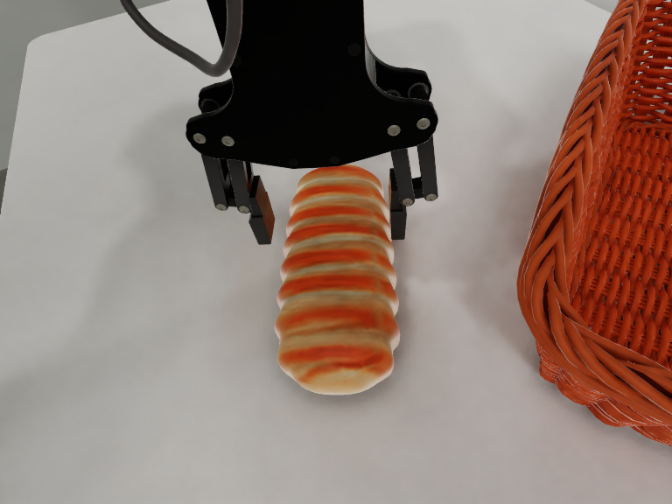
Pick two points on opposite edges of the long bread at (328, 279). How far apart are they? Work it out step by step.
True span ≈ 6.0 cm
Edge pixels: (282, 281), (396, 277)
Apparent span = √((396 - 282)² + (281 - 277)²) = 114 px
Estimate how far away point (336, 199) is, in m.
0.227
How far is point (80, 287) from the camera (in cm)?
26.2
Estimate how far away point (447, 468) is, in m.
0.180
